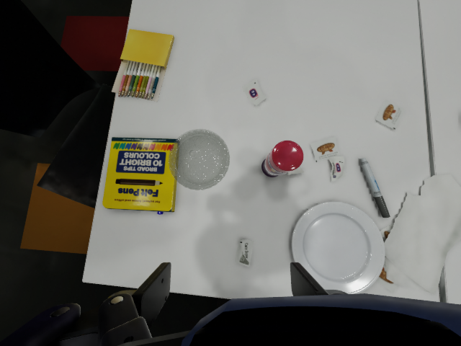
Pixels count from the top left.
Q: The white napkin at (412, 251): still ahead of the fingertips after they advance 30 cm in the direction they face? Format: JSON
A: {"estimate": false}
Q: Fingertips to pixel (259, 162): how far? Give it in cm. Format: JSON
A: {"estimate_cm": 27.5}
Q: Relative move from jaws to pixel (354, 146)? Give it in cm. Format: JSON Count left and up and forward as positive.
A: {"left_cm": -28.6, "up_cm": 16.0, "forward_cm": 22.7}
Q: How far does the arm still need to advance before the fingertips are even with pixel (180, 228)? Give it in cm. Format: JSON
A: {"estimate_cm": 24.1}
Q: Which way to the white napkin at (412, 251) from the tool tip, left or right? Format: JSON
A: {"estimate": "right"}
